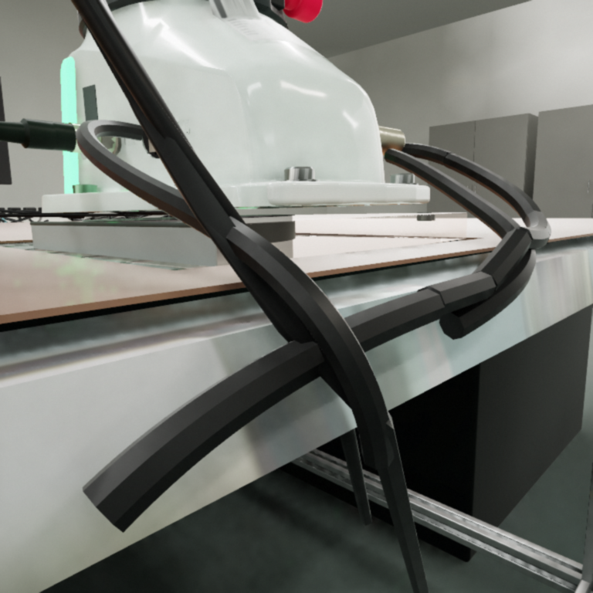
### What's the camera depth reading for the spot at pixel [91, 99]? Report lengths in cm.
26.7

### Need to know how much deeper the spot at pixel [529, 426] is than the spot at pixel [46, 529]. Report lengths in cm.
119.2

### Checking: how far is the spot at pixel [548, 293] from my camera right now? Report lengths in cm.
25.2

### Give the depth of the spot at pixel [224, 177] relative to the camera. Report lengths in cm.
22.2

